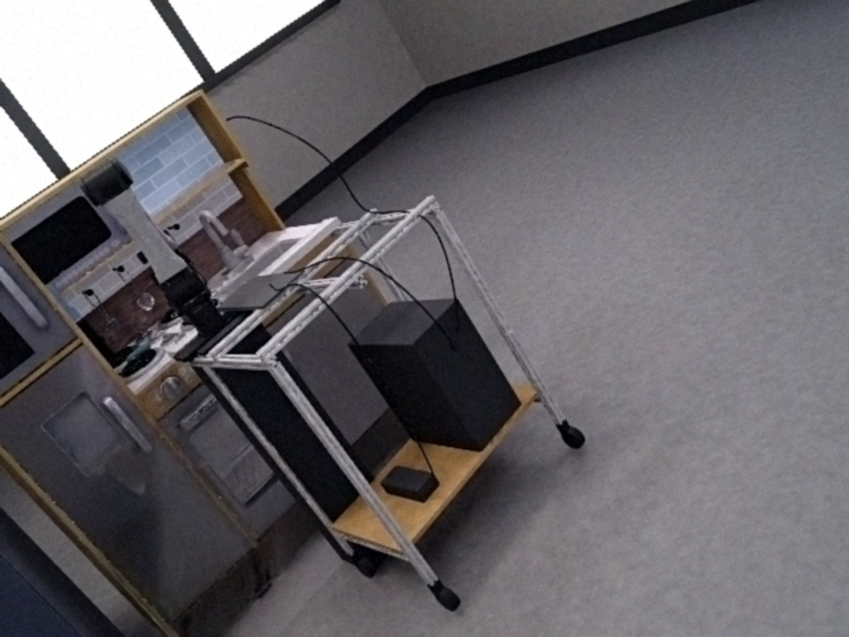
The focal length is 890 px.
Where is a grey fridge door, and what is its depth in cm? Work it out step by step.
Position in the image: (169, 552)
Edge pixels: (33, 383), (206, 590)
Apparent span = √((206 − 33)² + (590 − 383)²) = 270 px
True span ≈ 65.0 cm
Distance from the camera = focal length × true span ÷ apparent span = 890 × 65.0 ÷ 270 = 214.3 cm
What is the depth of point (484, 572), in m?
1.874
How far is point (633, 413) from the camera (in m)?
2.058
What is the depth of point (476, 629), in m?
1.748
